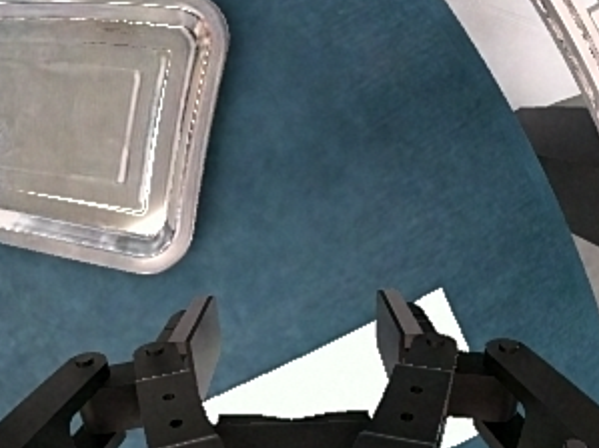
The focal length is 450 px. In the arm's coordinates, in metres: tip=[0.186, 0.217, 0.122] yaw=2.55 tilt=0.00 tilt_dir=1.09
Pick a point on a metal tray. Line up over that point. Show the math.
Metal tray: at (105, 145)
Going straight down, the gripper lands at: (298, 224)
Offset right in the picture ≈ -0.127 m
Offset up in the picture ≈ 0.062 m
Picture right, in the arm's axes = (cos(yaw), sin(yaw)) = (cos(2.55), sin(2.55)) = (-0.830, 0.558)
Picture up, in the arm's axes = (-sin(yaw), cos(yaw)) = (-0.558, -0.830)
Move = offset right × picture right + offset up × picture up = -0.127 × (-0.830, 0.558) + 0.062 × (-0.558, -0.830) = (0.071, -0.122) m
Target = tip + move = (0.186, 0.217) + (0.071, -0.122) = (0.257, 0.095) m
Distance to move = √(0.071² + (-0.122)²) = 0.141 m
Lined up to begin with (within 0.02 m)? 0.141 ≥ 0.02, so no
